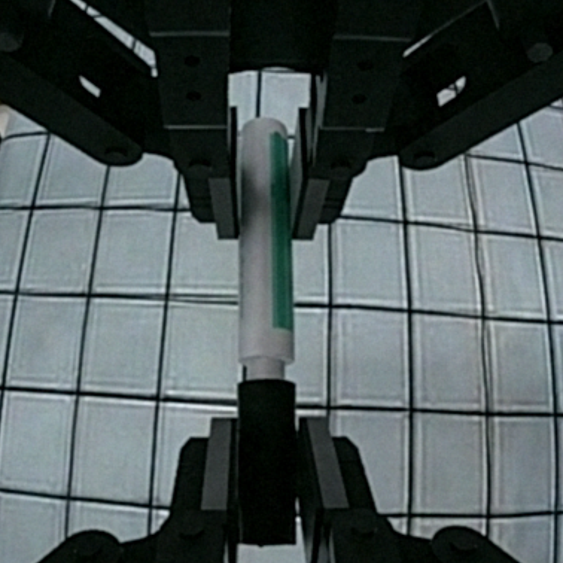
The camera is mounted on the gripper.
Input: Please tell me the depth of the white marker at (x=273, y=285) as seen from the camera. Tell me briefly.
Output: About 151 mm from the camera.
Input: How far does the white marker at (x=273, y=285) sit from the surface at (x=382, y=453)? Tell me briefly.
Output: It's about 123 mm.
Input: depth of the surface at (x=349, y=478)
Tell me briefly.
Output: Roughly 120 mm.
Input: The surface at (x=441, y=343) — depth? Tell me briefly.
Output: The depth is 259 mm.
Input: The surface at (x=429, y=395) — depth? Tell me briefly.
Output: 249 mm.
Input: Q: distance between the surface at (x=429, y=395) and the surface at (x=457, y=344)? Tell me briefly.
Output: approx 28 mm
Input: What's the distance from my viewpoint to the surface at (x=457, y=344)? Tell me briefly.
Output: Maybe 259 mm.
